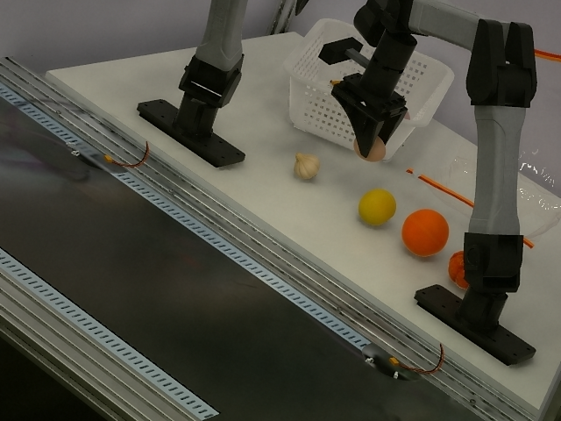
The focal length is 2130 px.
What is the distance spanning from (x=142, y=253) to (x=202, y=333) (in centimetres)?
20.9

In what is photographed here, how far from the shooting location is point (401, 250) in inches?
136.17

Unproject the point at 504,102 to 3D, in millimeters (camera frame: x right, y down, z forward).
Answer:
(337, -163, 3208)

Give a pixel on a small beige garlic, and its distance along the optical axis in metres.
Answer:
(308, 168), 3.551 metres

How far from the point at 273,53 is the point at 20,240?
1.09 m

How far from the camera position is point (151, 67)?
378.6 centimetres

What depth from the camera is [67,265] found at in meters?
3.05

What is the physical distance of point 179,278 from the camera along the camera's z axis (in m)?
3.12

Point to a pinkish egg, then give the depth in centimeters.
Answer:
(376, 148), 350.4 centimeters

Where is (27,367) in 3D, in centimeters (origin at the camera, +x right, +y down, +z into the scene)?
(-50.3, 31.1, 424.5)

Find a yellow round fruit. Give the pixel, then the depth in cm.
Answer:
(373, 209), 347.1 cm

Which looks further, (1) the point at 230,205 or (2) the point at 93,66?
(2) the point at 93,66

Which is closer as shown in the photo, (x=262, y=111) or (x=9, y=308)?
(x=9, y=308)

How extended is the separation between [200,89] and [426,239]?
0.46 m

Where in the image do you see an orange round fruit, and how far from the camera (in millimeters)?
[420,237], 3419 millimeters

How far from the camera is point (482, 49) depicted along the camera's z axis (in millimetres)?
3213

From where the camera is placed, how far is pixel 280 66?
13.099 ft

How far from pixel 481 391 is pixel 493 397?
19 mm

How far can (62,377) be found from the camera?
281.7 centimetres

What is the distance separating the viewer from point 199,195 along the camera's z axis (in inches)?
133.50

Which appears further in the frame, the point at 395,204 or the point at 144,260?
the point at 395,204
